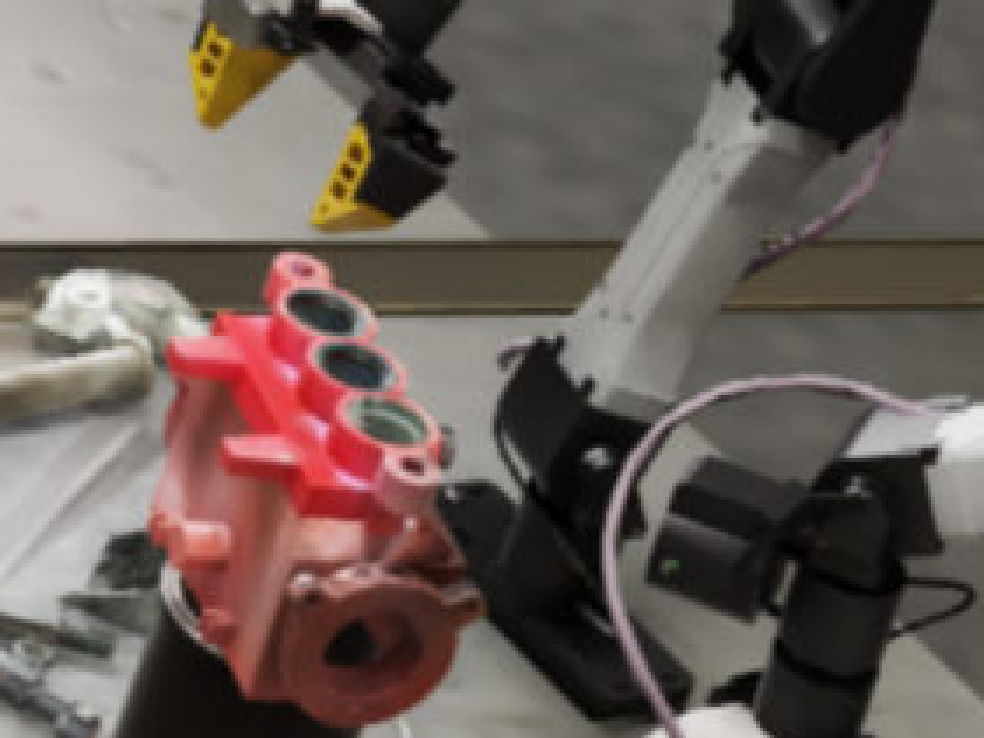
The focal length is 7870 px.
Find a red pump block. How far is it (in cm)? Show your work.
Position in the image: (320, 421)
Edges: (193, 335), (431, 692)
Size in the image = sqrt((431 - 193)^2 + (692 - 335)^2) = 429 px
Actual size: about 21.0 cm
Depth = focal length * actual size / size in the image = 7870 * 21.0 / 429 = 385.2 cm
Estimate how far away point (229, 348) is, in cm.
385.2
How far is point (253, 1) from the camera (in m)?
3.968
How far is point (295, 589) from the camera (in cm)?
377.7
